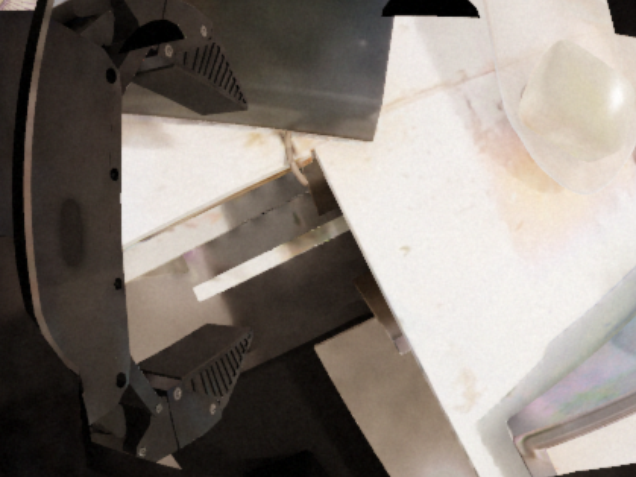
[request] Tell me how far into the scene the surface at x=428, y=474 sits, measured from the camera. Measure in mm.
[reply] approximately 605 millimeters
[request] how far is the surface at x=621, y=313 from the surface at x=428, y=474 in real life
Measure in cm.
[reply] approximately 48.8 centimeters
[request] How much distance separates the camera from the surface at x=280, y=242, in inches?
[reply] approximately 41.9 inches
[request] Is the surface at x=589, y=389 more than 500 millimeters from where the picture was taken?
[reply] no
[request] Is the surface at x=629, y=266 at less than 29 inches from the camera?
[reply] yes
